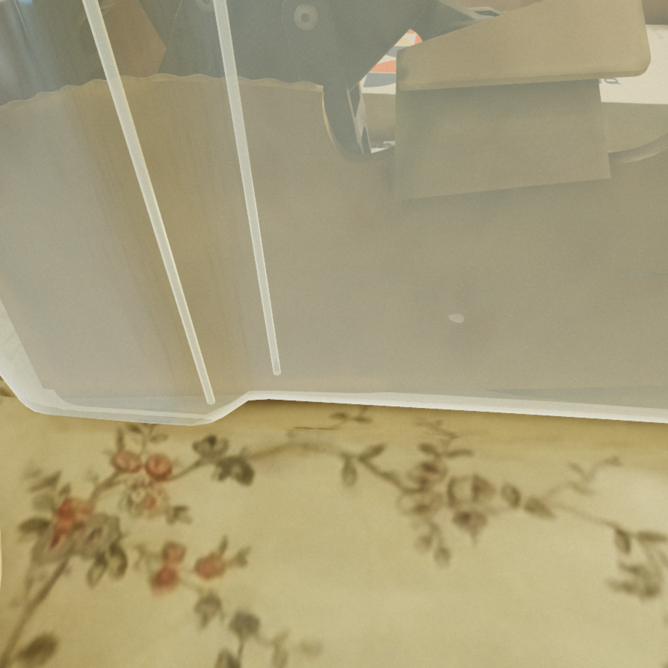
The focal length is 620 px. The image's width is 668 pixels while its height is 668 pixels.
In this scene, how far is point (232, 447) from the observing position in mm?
174

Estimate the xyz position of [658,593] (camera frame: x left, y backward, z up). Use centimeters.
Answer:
(-7.0, -13.6, -5.6)

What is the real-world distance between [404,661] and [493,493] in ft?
0.15

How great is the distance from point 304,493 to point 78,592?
58mm

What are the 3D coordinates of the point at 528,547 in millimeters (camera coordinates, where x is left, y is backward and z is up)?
(-45, -145, -49)

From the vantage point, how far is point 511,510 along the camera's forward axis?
0.15m

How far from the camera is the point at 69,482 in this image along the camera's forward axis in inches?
6.72

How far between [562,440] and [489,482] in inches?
1.52

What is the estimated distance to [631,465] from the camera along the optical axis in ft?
0.53

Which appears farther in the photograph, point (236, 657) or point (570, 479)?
point (570, 479)

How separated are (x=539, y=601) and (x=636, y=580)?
0.02 meters

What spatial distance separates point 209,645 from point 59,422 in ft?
0.27

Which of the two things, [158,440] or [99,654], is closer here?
[99,654]

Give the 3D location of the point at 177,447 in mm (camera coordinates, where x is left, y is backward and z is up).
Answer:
(44, -176, -32)

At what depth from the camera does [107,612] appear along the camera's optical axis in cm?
14.4

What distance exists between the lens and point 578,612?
0.438 ft

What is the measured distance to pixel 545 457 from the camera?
6.46 inches

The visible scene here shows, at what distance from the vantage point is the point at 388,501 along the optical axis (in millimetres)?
156

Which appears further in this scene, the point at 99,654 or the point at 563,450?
the point at 563,450

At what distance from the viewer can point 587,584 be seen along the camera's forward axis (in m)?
0.14
